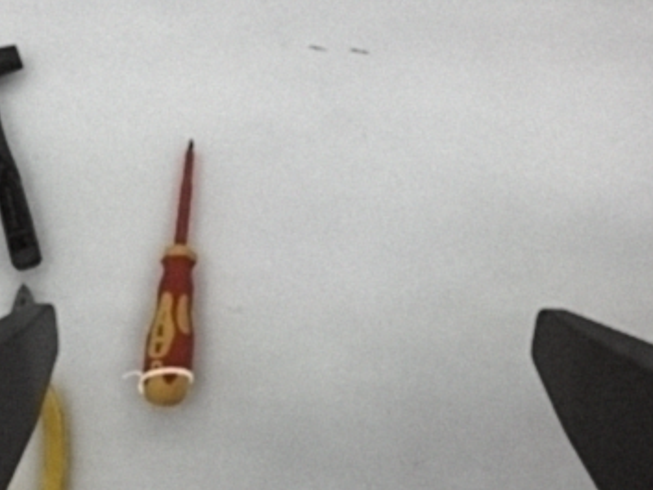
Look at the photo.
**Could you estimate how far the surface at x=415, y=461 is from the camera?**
About 14.9in

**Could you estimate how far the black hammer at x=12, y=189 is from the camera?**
About 16.0in

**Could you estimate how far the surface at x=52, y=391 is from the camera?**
About 13.9in

